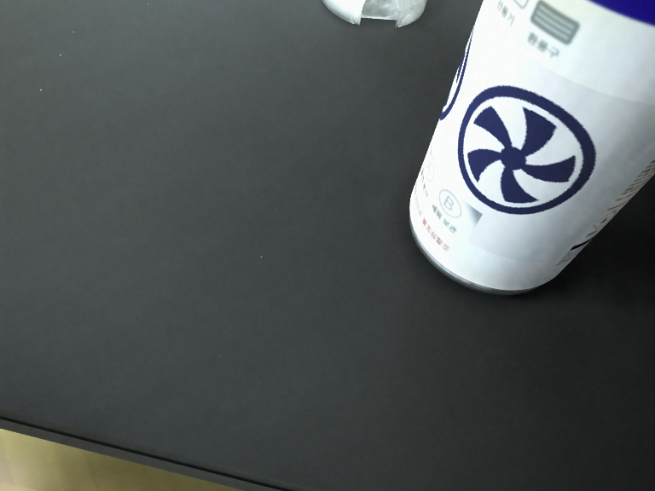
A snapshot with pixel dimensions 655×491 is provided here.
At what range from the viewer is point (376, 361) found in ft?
0.49

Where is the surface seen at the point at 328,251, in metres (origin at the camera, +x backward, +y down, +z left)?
(-0.171, 0.002, 0.000)

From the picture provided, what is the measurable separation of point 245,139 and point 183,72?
50 mm

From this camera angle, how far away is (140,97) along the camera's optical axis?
20.5cm

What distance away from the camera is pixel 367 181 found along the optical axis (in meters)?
0.19

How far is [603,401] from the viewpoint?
0.491ft

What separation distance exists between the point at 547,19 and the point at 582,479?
121mm

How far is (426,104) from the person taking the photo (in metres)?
0.22

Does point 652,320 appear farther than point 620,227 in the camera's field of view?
No

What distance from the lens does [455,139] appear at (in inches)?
5.31

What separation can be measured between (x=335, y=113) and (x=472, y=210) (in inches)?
3.71

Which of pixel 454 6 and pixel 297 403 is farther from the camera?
pixel 454 6

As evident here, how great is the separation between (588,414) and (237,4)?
241 millimetres

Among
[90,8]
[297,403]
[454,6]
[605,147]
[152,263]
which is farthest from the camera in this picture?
[454,6]

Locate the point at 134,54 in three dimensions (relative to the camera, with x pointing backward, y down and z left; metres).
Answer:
(-0.221, -0.088, 0.088)

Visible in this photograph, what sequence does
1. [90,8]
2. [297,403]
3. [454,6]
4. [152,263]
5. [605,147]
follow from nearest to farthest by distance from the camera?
1. [605,147]
2. [297,403]
3. [152,263]
4. [90,8]
5. [454,6]

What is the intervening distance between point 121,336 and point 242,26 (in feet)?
0.55

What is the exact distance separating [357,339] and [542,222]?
6.4 cm

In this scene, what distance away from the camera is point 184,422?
134mm

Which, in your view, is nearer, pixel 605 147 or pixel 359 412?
pixel 605 147

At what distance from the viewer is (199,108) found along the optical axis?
0.20m

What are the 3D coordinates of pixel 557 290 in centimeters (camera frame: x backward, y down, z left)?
(-17.1, 1.6, -8.1)

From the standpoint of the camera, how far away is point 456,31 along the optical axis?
0.847 ft
